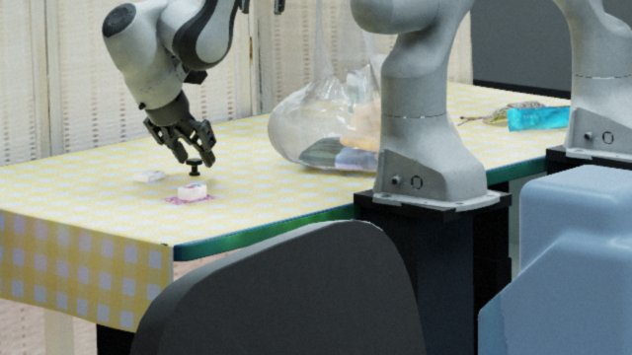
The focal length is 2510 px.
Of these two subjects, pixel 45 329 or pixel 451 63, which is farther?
pixel 451 63

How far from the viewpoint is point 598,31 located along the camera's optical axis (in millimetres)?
4462

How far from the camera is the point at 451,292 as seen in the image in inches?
165.91

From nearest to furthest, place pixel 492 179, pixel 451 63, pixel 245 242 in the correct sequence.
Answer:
1. pixel 245 242
2. pixel 492 179
3. pixel 451 63

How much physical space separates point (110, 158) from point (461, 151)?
30.46 inches

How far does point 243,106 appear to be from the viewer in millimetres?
4994

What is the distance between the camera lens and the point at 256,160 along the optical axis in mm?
4571

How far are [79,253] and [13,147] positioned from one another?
1.992 ft

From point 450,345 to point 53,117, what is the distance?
0.948 m

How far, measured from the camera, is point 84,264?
4081 millimetres

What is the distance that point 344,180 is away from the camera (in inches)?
172.57

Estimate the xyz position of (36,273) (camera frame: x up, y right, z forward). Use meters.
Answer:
(-0.160, -0.466, 4.173)

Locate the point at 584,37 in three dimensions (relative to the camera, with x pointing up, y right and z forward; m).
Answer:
(0.249, 0.478, 4.477)

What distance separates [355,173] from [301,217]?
0.352 metres

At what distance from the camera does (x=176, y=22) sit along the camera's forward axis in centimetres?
421.9

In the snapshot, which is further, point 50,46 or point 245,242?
point 50,46

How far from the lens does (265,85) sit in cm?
549.2

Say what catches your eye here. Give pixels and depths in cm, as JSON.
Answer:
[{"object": "small block", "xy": [189, 195], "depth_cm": 422.7}, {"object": "pink patterned card", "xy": [210, 197], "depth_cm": 425.7}, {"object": "small white eraser", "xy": [150, 175], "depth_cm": 440.1}]
